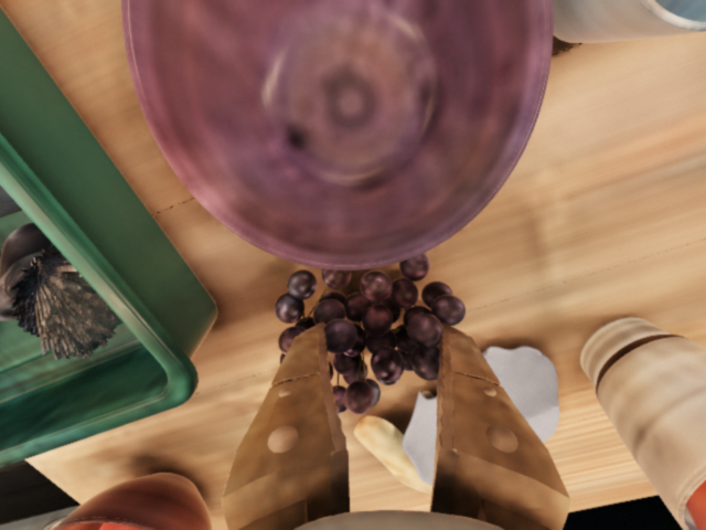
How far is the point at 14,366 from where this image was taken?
10.33 inches

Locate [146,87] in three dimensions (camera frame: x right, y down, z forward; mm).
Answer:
(-80, -69, 118)

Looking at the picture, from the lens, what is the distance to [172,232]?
21.2cm

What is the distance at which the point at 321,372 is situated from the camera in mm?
119

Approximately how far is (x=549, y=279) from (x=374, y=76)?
0.606 feet

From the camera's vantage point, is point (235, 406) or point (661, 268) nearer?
point (661, 268)

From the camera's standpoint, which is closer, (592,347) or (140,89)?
(140,89)

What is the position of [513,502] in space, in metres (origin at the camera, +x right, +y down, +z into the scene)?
(0.044, 0.064, 0.075)

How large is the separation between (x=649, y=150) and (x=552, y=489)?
212 millimetres

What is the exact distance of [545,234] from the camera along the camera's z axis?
0.193 metres

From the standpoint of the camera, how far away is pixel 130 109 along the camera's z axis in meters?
0.183

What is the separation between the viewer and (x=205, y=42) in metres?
0.133

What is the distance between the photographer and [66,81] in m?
0.180

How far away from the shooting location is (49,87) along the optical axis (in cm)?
16.9

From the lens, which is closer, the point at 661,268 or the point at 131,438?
the point at 661,268

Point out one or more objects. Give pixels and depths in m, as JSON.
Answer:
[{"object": "dark red grapes", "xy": [415, 353], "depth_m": 0.152}]

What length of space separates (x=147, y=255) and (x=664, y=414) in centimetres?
31.4

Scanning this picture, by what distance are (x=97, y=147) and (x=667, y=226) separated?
0.374 m
